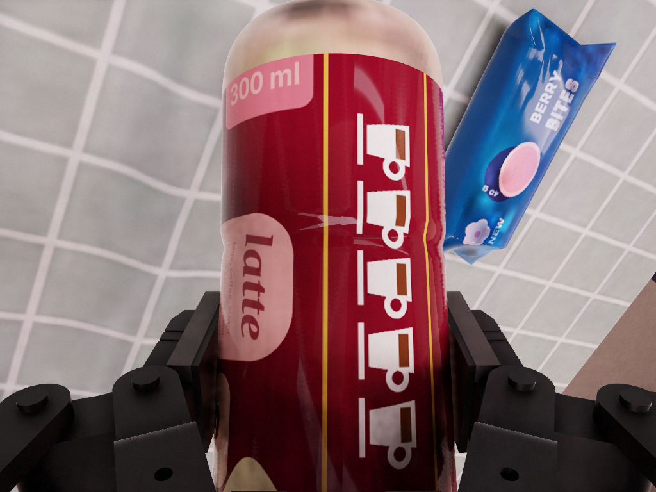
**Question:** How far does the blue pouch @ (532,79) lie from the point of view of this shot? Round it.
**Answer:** Approx. 0.22m.

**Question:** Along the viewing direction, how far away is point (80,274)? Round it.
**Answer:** Approx. 0.23m.

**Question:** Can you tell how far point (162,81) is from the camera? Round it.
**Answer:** Approx. 0.20m.

